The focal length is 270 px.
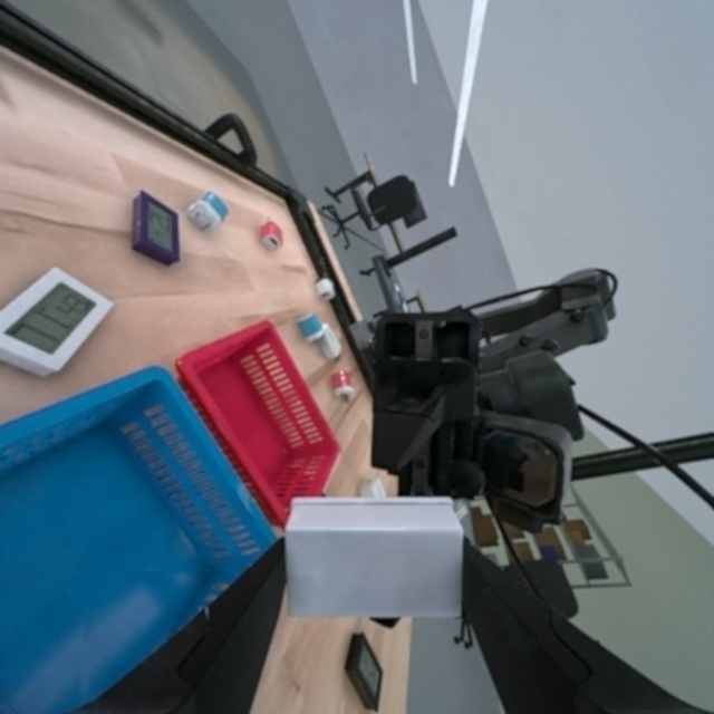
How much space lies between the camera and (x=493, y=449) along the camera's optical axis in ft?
0.572

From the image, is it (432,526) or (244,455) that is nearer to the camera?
(432,526)

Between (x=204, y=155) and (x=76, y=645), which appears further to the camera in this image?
(x=204, y=155)

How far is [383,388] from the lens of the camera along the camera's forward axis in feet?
0.509

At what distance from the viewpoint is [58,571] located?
13.2cm

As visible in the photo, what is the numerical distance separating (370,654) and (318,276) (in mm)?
569

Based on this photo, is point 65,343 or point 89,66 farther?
point 89,66

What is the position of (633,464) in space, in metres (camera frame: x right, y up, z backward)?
(0.510, -0.199, -0.504)

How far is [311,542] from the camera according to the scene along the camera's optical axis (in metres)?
0.085

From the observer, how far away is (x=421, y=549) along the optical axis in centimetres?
8.5

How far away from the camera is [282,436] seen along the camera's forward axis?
11.72 inches

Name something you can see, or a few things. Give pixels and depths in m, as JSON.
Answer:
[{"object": "red plastic basket", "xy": [232, 408], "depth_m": 0.258}, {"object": "black box", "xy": [359, 674], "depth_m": 0.269}, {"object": "purple digital timer", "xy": [148, 212], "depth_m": 0.234}, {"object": "white box", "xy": [374, 556], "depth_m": 0.085}]

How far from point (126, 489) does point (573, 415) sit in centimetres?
30.7

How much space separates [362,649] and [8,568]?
1.020ft

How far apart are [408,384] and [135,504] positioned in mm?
183

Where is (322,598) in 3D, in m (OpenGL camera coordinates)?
(-0.011, -0.076, -0.086)

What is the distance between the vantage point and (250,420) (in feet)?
0.895

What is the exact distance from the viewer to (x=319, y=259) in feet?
1.838
